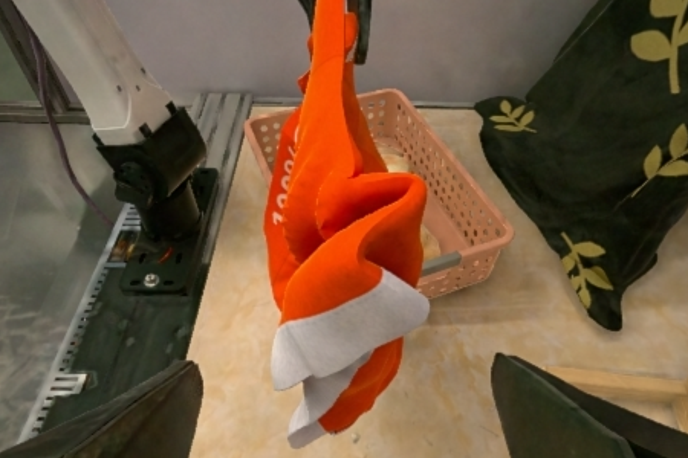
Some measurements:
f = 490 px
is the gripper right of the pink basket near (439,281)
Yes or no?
no
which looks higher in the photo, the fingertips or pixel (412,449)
The fingertips are higher in the photo.
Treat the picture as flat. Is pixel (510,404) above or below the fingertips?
Pixel (510,404) appears below the fingertips in the picture.
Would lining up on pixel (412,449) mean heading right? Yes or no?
yes
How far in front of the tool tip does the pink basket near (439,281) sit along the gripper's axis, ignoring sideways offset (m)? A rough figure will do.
I'd say 0.26 m.
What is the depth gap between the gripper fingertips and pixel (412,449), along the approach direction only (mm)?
Approximately 104 mm.
